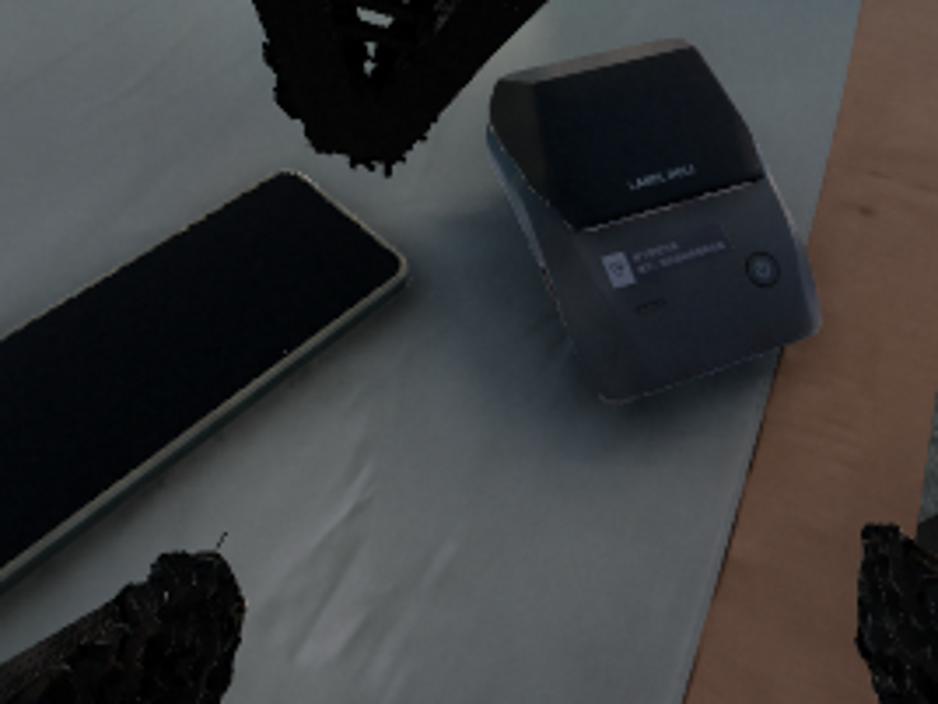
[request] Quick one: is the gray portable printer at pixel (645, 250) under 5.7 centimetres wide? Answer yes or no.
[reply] no
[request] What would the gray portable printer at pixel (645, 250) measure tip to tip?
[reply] approximately 11.7 centimetres
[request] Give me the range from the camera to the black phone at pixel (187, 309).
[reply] approximately 22.0 centimetres
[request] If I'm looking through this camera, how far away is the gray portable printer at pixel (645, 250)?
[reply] approximately 19.8 centimetres
